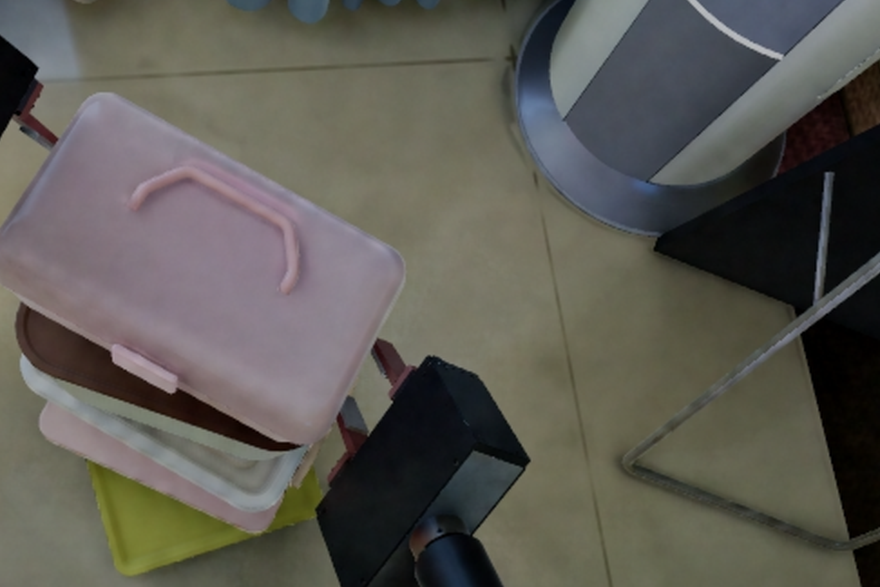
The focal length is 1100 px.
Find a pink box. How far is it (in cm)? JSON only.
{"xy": [209, 247], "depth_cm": 72.1}
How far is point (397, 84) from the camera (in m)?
1.475
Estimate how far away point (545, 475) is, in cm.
136.0
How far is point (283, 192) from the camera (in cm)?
74.7
